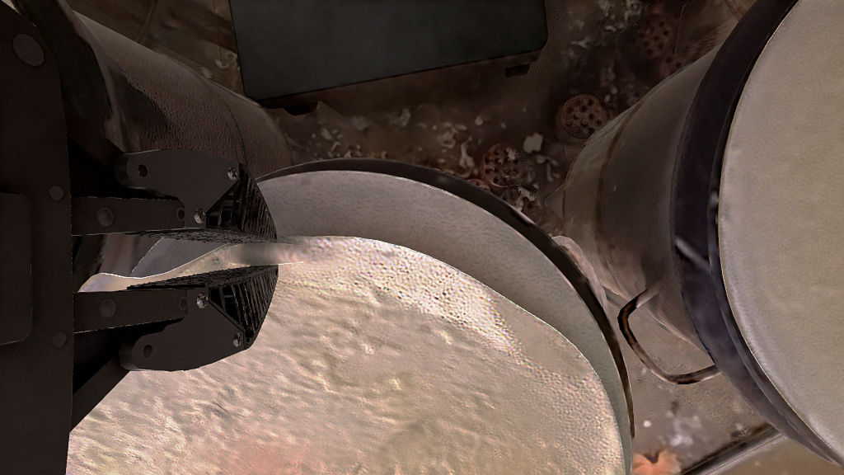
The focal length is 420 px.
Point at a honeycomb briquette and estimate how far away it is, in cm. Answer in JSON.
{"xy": [517, 152], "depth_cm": 97.1}
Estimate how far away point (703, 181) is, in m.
0.285
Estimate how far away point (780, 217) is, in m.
0.249
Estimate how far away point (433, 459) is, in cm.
27.6
